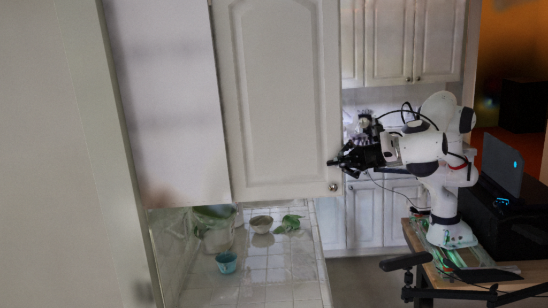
Prompt: What's the actual width across the cabinet door near (360, 186)? Tell me briefly.
Response: That'd be about 1.0 ft.

Prompt: What's the actual width across the blue cup near (230, 258)? Tell me briefly.
Response: That'd be about 0.3 ft.

Prompt: Not the pixel distance, the real one: how far is the green cloth near (287, 226) from the cabinet door near (360, 186)? Tell me briefly.
Response: It comes to 4.1 ft.

Prompt: How far does the bowl lie from the point of view of this shot? Tell me briefly.
Response: The bowl sits about 7.2 ft away.

Prompt: What's the depth of the green cloth in this frame? Tell me briefly.
Response: Depth: 7.0 ft.

Prompt: Let me check the distance from the laptop near (516, 191) to the bowl near (259, 223). Tell me briefly.
Response: ~4.0 ft

